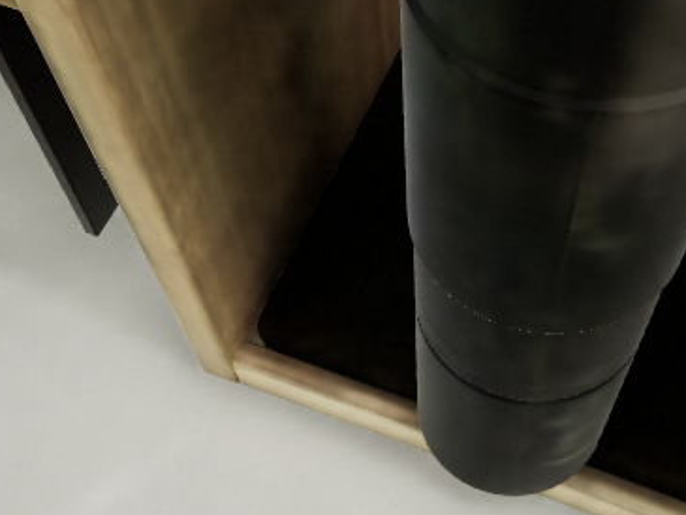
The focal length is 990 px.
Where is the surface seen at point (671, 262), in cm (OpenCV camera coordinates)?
(4.1, 0.1, 12.2)

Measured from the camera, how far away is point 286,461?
209mm

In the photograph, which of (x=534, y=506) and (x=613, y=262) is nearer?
(x=613, y=262)

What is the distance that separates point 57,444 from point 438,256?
0.399 ft

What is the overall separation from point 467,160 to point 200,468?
126 mm

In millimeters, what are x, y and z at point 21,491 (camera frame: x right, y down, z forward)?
(-67, 49, 210)

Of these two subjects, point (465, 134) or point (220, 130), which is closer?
point (465, 134)

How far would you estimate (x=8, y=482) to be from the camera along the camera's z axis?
0.211m

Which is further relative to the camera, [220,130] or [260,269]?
[260,269]

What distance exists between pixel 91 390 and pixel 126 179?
8.1 cm

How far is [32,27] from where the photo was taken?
129 mm

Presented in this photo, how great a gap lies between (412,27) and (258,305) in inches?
4.77

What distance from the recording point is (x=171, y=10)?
14.3 cm

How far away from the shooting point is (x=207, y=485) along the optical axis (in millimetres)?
207

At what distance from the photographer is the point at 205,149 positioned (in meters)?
0.167

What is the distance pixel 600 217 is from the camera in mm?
104

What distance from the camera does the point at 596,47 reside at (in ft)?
0.276
